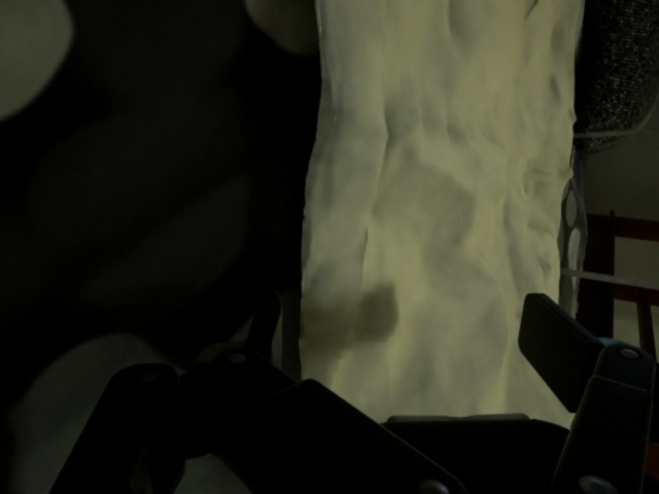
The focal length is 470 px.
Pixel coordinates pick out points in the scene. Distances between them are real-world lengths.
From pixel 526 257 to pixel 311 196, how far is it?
17.0 cm

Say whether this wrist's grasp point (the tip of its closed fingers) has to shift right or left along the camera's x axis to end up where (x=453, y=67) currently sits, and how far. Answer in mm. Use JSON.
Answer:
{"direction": "right", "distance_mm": 21}

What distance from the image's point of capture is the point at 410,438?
88mm

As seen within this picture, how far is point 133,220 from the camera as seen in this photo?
0.162m

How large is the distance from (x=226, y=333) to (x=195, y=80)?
9.3 centimetres

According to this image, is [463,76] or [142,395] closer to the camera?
[142,395]

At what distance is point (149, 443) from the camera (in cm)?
9.0

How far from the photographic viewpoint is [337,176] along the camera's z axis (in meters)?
0.152

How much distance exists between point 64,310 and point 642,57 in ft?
2.474

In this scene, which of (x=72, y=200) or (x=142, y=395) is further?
(x=72, y=200)

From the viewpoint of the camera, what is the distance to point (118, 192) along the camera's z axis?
158mm

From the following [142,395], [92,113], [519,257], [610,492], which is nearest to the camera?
[610,492]

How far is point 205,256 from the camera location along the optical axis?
170 mm

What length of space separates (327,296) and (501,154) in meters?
0.095

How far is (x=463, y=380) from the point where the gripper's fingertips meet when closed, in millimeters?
65

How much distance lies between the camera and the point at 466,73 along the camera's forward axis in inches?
6.88

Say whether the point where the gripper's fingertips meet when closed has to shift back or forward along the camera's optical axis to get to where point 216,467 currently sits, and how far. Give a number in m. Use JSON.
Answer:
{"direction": "forward", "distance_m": 0.053}

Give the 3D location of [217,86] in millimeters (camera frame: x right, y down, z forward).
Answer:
(-36, -52, 154)

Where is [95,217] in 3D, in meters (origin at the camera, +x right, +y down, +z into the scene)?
(-0.078, -0.010, 0.160)

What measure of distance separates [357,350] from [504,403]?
108 mm

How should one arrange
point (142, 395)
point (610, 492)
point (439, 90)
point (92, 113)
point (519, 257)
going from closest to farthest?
1. point (610, 492)
2. point (142, 395)
3. point (92, 113)
4. point (439, 90)
5. point (519, 257)

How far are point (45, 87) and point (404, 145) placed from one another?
111 millimetres

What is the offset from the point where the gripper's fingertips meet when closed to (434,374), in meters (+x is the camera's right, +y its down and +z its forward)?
(0.021, 0.035, 0.034)

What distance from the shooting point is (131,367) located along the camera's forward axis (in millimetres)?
107

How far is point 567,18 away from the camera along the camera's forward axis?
0.908 feet

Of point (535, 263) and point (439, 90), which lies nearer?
point (439, 90)

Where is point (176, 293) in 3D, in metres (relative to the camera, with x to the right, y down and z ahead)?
(-0.055, 0.017, 0.172)
